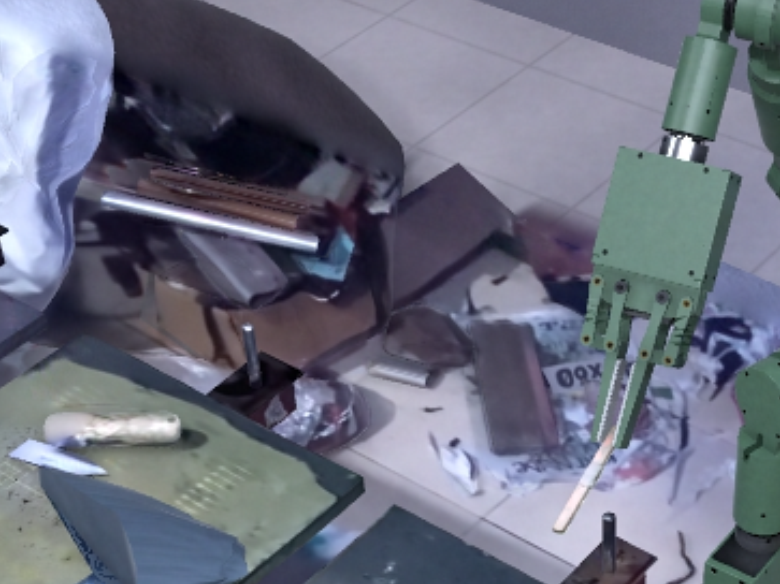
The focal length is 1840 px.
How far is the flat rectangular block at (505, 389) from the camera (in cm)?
337.8
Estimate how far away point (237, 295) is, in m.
3.199
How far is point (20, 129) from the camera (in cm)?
308.0
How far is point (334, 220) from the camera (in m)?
3.354
